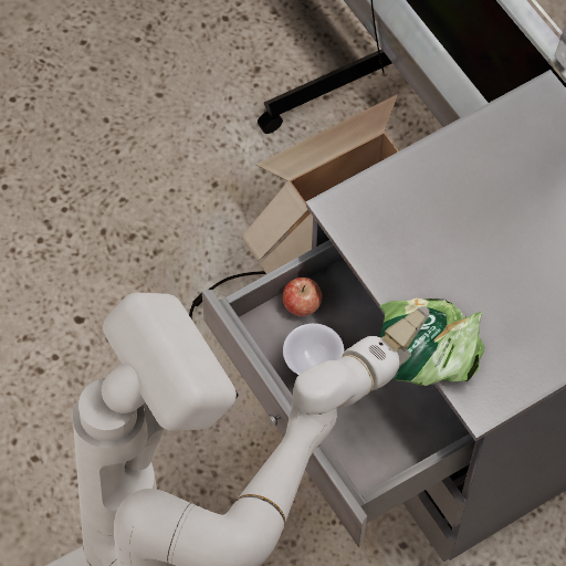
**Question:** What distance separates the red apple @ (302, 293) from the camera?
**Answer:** The depth is 3.62 metres.

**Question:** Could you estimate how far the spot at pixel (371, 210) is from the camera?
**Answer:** Roughly 3.53 metres from the viewpoint.

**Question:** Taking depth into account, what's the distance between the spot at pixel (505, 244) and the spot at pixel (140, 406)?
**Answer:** It comes to 0.95 metres.

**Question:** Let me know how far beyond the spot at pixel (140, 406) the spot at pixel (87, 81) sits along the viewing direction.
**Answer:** That's about 1.73 metres.

